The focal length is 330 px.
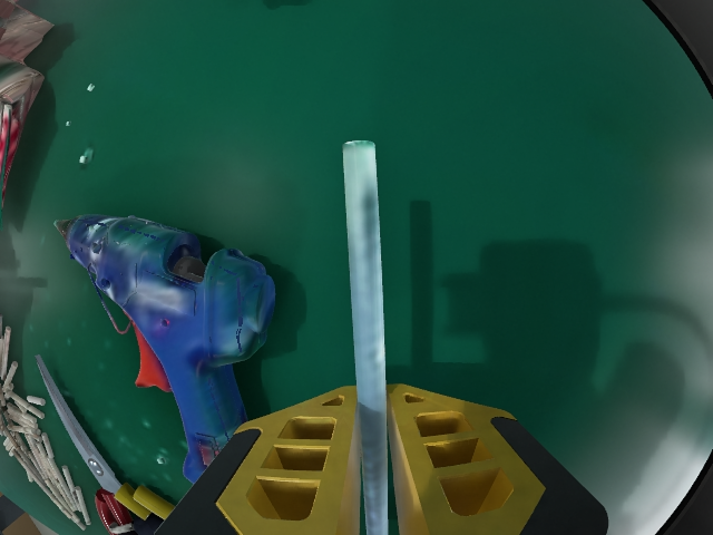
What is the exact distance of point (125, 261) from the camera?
9.3cm

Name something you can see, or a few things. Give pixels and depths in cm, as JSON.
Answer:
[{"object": "translucent glue stick", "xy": [364, 242], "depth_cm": 7.1}, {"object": "blue hot glue gun", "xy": [155, 285], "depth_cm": 9.3}]

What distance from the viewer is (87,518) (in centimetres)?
13.7

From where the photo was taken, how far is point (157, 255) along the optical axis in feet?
0.305

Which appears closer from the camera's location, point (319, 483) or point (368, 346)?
point (319, 483)

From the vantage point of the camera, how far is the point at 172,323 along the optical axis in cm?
9.5

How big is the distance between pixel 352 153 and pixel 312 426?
6.3 centimetres

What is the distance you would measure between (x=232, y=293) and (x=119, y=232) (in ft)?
0.166

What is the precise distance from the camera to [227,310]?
0.093 metres

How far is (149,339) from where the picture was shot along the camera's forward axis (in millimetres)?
97

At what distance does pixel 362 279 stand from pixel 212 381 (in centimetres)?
6.9

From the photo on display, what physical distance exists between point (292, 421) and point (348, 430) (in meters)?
0.014

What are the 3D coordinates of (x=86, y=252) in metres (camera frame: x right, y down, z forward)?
(-0.104, -0.006, 0.096)

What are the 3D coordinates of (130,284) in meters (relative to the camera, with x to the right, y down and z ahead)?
(-0.078, 0.006, 0.094)

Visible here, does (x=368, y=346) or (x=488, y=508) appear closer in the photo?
(x=488, y=508)

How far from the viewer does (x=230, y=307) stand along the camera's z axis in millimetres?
93

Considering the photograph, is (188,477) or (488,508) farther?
(188,477)

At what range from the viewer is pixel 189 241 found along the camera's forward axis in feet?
0.357
